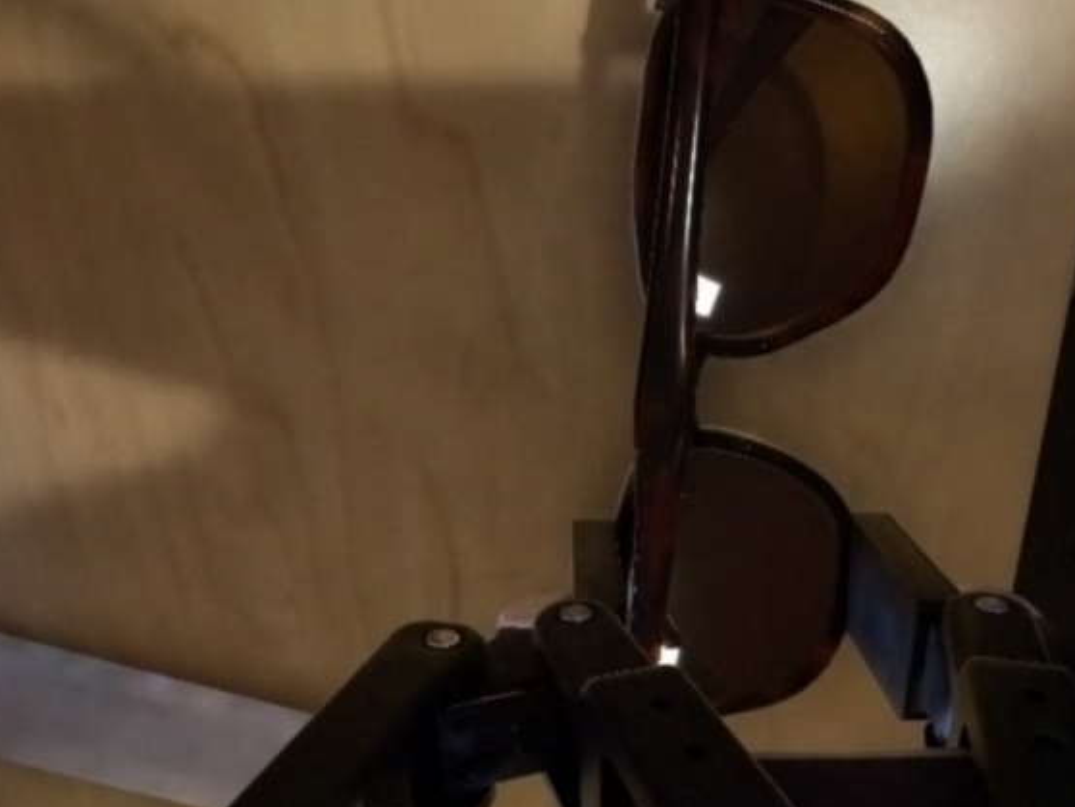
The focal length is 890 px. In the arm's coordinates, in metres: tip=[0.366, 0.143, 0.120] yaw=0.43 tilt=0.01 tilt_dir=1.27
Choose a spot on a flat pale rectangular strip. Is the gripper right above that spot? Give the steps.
Flat pale rectangular strip: at (68, 707)
Going straight down, the gripper lands at: (706, 514)
Gap right in the picture ≈ -0.148 m
Gap up in the picture ≈ -0.045 m
Picture right, in the arm's axes = (cos(yaw), sin(yaw)) = (cos(0.43), sin(0.43)) = (0.909, 0.417)
Picture up, in the arm's axes = (-sin(yaw), cos(yaw)) = (-0.417, 0.909)
Move = gap right * picture right + gap up * picture up = -0.148 * (0.909, 0.417) + (-0.045) * (-0.417, 0.909) = (-0.116, -0.103) m
Target = tip + move = (0.366, 0.143) + (-0.116, -0.103) = (0.250, 0.040) m
Distance to move = sqrt((-0.116)^2 + (-0.103)^2) = 0.155 m
Lined up (within 0.02 m)? 0.155 >= 0.02, so no
